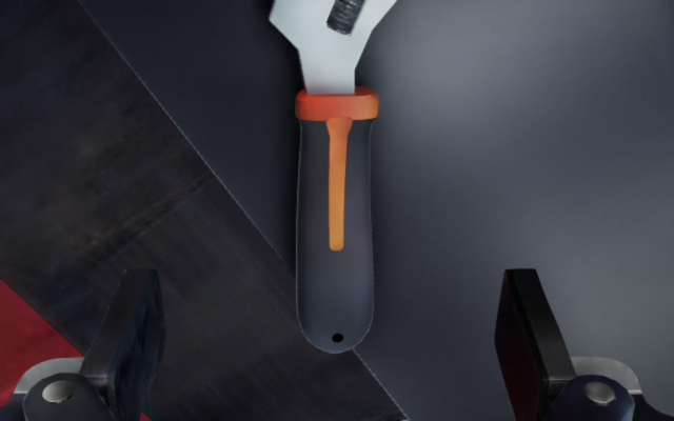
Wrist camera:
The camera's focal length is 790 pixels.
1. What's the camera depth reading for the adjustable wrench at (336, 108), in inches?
Approx. 9 inches
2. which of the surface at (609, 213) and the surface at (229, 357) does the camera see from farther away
The surface at (229, 357)
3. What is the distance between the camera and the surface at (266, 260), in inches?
Approx. 45 inches
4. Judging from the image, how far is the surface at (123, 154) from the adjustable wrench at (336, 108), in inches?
Approx. 34 inches
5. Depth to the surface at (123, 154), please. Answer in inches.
Approx. 41 inches
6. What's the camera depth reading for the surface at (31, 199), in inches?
Approx. 42 inches
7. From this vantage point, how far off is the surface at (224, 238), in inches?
Approx. 44 inches
